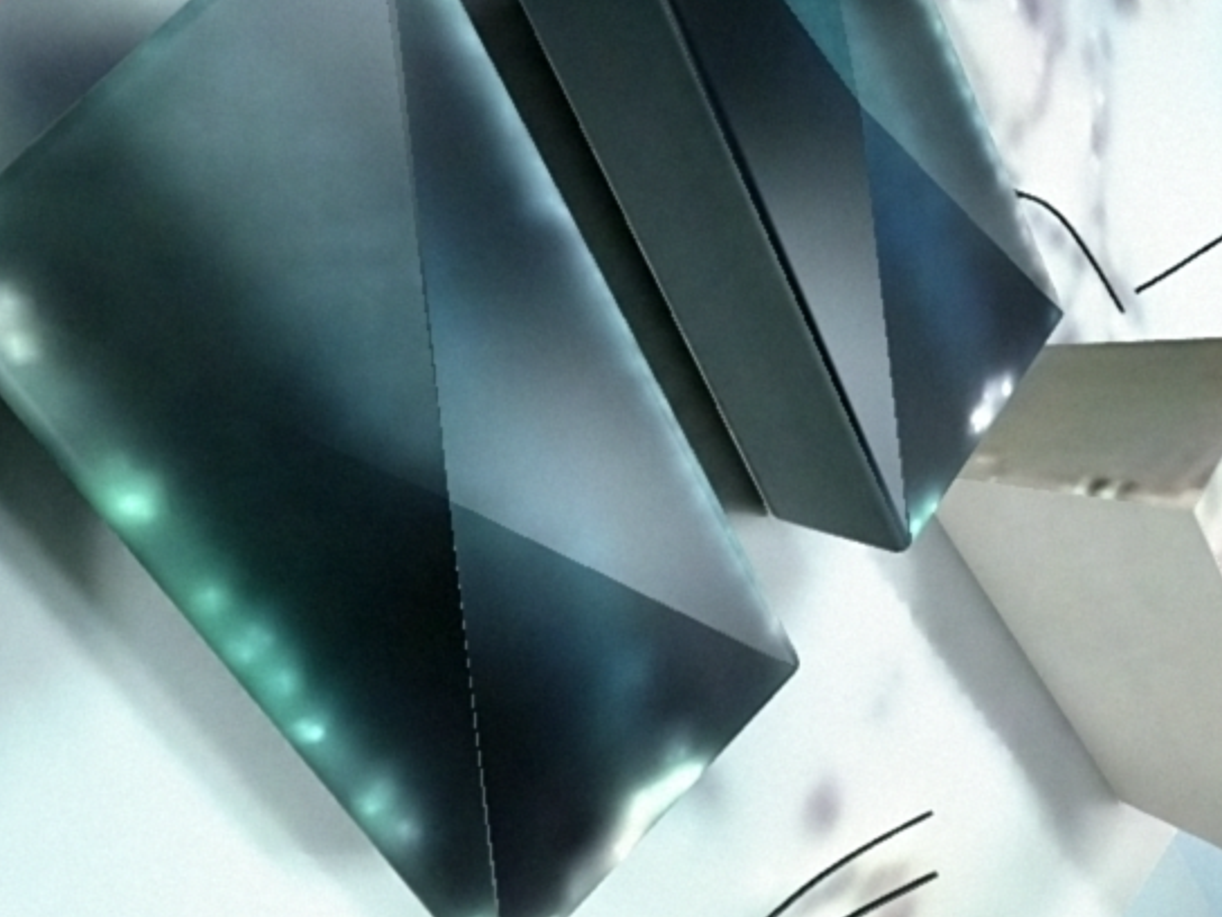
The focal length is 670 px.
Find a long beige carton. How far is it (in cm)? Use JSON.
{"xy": [1214, 504], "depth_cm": 21.9}
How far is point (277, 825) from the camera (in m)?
0.195
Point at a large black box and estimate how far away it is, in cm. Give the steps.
Location: (832, 324)
Opposite edges: (604, 171), (938, 11)
Apparent size = √((938 - 604)² + (171 - 11)²) = 370 px
Actual size ≈ 11.2 cm
Distance = focal length · actual size / apparent size = 670 · 11.2 / 370 = 20.3 cm
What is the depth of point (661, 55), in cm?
17.5
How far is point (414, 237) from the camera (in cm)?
14.4
